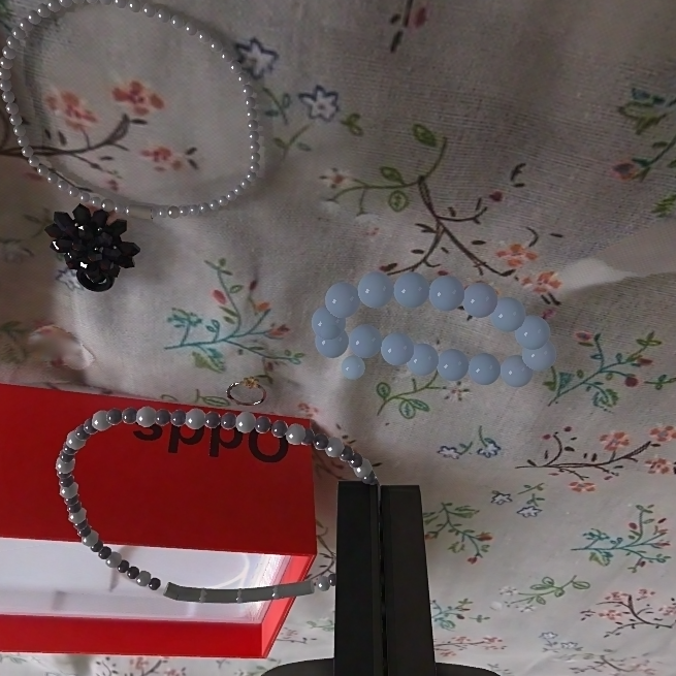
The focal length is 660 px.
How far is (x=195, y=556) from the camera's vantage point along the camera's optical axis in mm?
266

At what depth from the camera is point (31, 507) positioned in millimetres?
211

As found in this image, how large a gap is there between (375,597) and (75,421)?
0.173m

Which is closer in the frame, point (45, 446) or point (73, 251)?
point (73, 251)

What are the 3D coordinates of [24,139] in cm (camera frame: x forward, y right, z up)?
(17.2, -8.0, 5.1)

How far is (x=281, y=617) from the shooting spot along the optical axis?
0.258 metres

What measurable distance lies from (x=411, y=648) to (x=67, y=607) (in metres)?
0.230

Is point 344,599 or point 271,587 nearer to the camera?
point 344,599

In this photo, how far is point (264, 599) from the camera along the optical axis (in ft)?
0.449

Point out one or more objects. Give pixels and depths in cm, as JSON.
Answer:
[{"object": "black flower ring", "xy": [82, 236], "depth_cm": 18.7}, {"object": "thin seed bead bracelet", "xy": [92, 425], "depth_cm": 10.2}, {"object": "small bead bracelet", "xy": [40, 11], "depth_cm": 14.5}, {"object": "light blue bead bracelet", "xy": [480, 298], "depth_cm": 20.1}]

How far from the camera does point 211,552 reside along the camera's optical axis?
264 millimetres

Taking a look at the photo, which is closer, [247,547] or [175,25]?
[175,25]

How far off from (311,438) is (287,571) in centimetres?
17.5

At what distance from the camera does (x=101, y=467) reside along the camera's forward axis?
8.95 inches

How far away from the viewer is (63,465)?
0.109m

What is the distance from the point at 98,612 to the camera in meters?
0.277

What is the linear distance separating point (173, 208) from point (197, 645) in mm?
191

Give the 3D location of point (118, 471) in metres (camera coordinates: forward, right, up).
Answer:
(0.228, -0.075, -0.045)
